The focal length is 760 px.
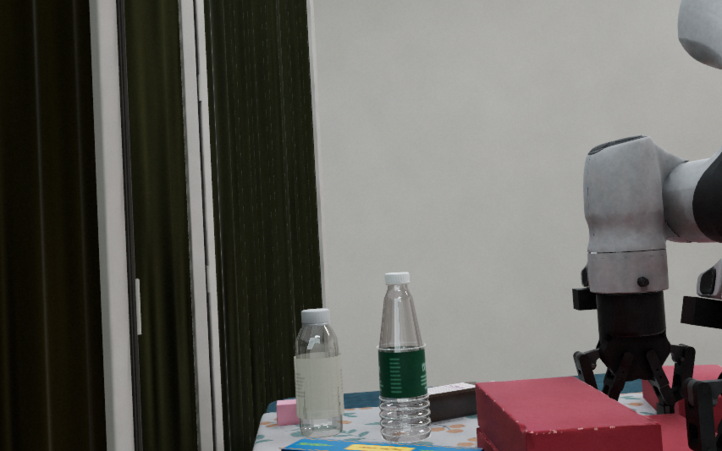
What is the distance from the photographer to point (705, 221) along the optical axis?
2.611ft

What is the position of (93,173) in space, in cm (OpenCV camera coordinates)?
(-20.5, -4.0, 58.9)

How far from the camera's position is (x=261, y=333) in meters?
1.46

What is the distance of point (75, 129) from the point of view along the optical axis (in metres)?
0.57

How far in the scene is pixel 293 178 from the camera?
1.65m

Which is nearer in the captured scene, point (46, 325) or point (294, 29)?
point (46, 325)

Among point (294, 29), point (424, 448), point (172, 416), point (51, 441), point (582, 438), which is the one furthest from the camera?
point (294, 29)

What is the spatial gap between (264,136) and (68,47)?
3.137 ft

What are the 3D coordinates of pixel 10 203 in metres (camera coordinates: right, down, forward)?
(-0.240, -0.015, 0.529)

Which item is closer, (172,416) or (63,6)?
(63,6)

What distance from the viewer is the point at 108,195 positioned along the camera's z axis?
588 millimetres

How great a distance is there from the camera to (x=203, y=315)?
1.26m

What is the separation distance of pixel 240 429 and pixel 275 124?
617 millimetres

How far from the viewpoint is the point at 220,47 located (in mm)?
1371

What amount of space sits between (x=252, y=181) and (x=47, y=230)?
920mm

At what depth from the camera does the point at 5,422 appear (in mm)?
512

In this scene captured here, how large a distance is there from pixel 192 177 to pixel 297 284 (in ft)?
1.48
